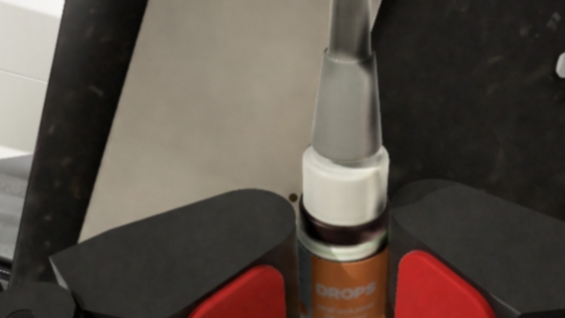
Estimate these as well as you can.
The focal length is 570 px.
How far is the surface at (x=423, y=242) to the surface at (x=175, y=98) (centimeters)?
about 15.9 centimeters
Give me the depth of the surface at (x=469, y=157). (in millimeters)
about 265 millimeters
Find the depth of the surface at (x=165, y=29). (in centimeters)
about 25.8 centimeters
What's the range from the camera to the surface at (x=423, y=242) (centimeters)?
about 13.1 centimeters
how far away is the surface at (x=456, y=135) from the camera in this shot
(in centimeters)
about 26.4 centimeters
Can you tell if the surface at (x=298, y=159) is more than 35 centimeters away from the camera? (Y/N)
N
